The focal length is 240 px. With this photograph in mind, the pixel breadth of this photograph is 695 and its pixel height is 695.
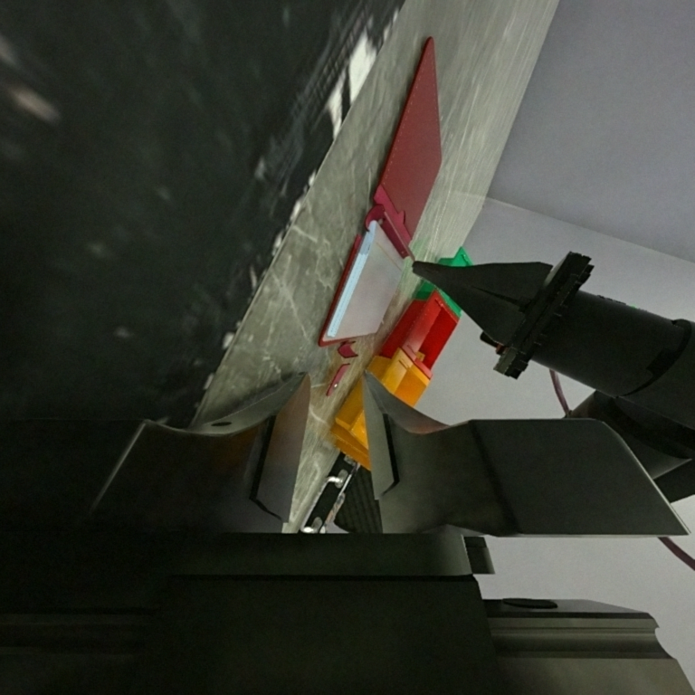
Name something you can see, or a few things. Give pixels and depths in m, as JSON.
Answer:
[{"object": "red storage bin", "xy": [423, 322], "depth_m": 0.334}, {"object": "red card holder", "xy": [369, 275], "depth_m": 0.148}]

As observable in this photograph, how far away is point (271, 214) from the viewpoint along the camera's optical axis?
7.5 cm

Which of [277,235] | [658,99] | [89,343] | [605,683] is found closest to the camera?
[605,683]

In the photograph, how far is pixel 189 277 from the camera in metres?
0.062

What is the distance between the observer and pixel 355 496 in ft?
2.137

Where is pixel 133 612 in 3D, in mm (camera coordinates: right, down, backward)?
(-22, 28, -25)

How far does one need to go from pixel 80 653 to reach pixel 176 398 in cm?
6.1

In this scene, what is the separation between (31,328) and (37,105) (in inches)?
1.34

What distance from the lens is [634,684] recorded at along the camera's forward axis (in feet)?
0.073

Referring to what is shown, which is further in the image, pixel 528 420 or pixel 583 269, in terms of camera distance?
pixel 583 269

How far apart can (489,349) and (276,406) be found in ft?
2.450

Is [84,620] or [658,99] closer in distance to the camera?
[84,620]

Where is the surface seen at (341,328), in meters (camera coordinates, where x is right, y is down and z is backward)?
(-0.004, -0.012, -0.148)

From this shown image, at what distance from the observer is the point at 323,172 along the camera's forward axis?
89mm

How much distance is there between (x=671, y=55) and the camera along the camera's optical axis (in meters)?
0.351

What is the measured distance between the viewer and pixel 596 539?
0.581m

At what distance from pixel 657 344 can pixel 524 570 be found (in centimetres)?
79.6

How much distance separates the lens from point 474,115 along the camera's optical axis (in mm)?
226
